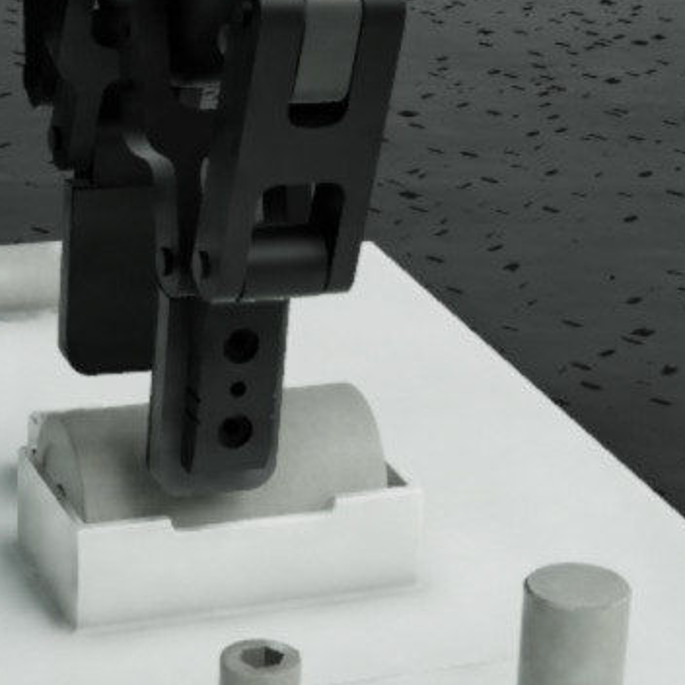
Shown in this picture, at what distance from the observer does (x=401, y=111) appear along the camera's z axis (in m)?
0.87

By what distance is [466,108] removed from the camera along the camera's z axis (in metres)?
0.87

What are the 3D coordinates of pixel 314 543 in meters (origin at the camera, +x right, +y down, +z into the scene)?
(-0.005, 0.036, 0.555)

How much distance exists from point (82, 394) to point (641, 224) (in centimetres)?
19.6

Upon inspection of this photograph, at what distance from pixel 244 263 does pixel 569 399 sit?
19.5cm

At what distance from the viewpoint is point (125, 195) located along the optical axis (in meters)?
0.57

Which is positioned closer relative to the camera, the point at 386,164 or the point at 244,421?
the point at 244,421

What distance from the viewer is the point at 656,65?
92.5 centimetres

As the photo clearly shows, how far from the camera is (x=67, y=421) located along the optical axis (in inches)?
21.59

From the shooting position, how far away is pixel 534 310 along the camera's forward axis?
72.5 cm

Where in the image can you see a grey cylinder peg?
[586,666]

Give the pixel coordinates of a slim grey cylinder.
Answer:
(30,277)

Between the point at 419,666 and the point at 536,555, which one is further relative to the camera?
the point at 536,555

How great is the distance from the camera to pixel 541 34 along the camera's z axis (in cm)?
95.2

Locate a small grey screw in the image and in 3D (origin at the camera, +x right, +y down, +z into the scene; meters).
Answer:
(255, 668), at (-0.014, 0.051, 0.484)

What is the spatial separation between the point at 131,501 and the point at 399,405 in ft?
0.39

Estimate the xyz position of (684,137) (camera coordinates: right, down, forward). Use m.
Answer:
(0.096, -0.058, 0.858)

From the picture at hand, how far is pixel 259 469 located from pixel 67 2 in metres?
0.09

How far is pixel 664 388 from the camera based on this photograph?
26.88 inches

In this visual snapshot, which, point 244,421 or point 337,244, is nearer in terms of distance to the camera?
point 337,244
